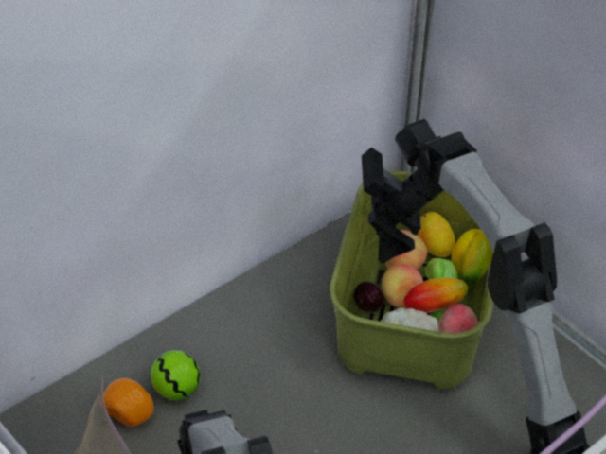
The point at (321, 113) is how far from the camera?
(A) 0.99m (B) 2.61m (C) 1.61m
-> (B) 2.61m
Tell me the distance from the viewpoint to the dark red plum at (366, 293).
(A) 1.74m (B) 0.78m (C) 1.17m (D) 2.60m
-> (D) 2.60m
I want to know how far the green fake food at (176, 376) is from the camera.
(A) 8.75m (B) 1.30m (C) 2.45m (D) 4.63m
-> (C) 2.45m
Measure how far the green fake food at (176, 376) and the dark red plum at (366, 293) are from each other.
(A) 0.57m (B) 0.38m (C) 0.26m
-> (B) 0.38m
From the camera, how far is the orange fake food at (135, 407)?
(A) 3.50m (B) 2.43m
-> (B) 2.43m
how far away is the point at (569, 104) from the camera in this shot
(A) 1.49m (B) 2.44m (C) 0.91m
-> (B) 2.44m
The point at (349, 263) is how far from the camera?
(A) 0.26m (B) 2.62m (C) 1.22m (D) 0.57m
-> (B) 2.62m
